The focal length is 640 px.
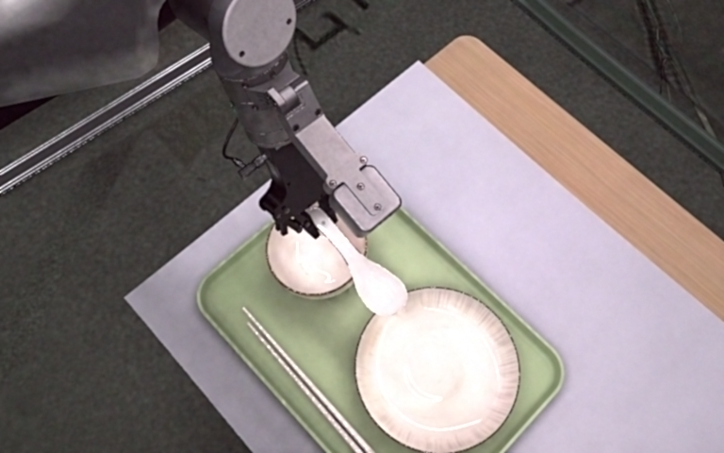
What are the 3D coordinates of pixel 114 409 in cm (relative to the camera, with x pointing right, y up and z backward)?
(-50.7, -37.4, -131.8)

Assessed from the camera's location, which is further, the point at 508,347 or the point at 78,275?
the point at 78,275

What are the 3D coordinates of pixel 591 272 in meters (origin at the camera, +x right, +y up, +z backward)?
(0.280, -0.056, -0.785)

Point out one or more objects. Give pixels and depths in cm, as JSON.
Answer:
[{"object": "cream plate", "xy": [423, 371], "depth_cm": 72.4}, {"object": "white chopstick", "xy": [278, 347], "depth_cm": 73.2}, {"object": "white soup spoon", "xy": [368, 277], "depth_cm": 66.4}]

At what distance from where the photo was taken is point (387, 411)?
0.703 m

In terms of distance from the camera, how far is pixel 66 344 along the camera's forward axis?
1.367 meters

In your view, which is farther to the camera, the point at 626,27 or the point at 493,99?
the point at 626,27

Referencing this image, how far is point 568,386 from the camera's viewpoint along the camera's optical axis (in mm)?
731

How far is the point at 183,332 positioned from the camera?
2.440ft

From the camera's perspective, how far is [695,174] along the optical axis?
5.126ft

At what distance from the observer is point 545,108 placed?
89.8 cm

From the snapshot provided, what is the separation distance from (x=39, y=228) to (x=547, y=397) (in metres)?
1.222

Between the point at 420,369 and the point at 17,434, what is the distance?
98.4 cm

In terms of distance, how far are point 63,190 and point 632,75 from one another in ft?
4.689

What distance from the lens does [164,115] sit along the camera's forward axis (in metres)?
1.594

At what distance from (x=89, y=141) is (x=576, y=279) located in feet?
4.011

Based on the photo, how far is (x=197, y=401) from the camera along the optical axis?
4.355 ft

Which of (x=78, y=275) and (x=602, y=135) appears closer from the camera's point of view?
(x=78, y=275)
